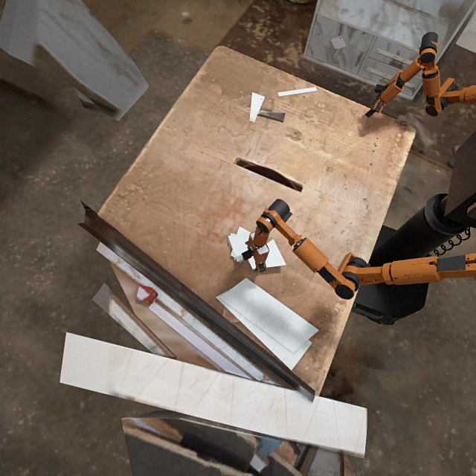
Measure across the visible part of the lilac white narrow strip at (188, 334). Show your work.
Real size: about 39.2 cm
Opposite edges: (151, 305), (239, 375)
Size in the image = sqrt((239 - 151)^2 + (375 - 305)^2) = 112 px
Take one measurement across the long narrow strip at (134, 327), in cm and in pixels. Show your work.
Real size: about 33.1 cm
Opposite edges: (98, 290), (163, 356)
Size in the image = sqrt((163 - 98)^2 + (356 - 290)^2) = 93 px
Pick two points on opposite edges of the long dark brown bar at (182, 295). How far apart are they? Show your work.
Real size: about 105.1 cm
Opposite edges: (84, 216), (313, 401)
Size in the image = sqrt((313 - 84)^2 + (401 - 216)^2) = 294 px
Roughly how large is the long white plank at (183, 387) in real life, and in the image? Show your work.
Real size: about 102.3 cm
Opposite edges: (63, 357), (366, 434)
Size in the image = sqrt((366 - 63)^2 + (434 - 357)^2) = 313 px
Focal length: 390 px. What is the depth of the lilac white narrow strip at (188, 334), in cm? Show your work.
Depth = focal length * real size / size in the image = 390 * 39.2 / 112 = 136.5 cm
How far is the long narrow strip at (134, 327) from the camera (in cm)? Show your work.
Depth = focal length * real size / size in the image = 390 * 33.1 / 93 = 138.8 cm
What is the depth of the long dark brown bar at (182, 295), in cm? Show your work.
Depth = focal length * real size / size in the image = 390 * 105.1 / 294 = 139.4 cm
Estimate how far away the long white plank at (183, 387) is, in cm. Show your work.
Depth = focal length * real size / size in the image = 390 * 102.3 / 313 = 127.5 cm
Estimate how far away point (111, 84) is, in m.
2.226
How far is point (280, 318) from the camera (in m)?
1.373
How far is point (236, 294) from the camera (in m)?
1.398
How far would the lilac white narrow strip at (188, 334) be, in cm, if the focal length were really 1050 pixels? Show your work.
Depth = focal length * real size / size in the image = 1050 * 39.2 / 112 = 367.5 cm
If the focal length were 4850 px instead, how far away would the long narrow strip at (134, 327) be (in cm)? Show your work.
Depth = focal length * real size / size in the image = 4850 * 33.1 / 93 = 1726.2 cm
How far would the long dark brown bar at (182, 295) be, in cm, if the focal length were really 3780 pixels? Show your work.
Depth = focal length * real size / size in the image = 3780 * 105.1 / 294 = 1351.3 cm
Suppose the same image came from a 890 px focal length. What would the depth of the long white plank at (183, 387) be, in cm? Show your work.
Depth = focal length * real size / size in the image = 890 * 102.3 / 313 = 290.9 cm
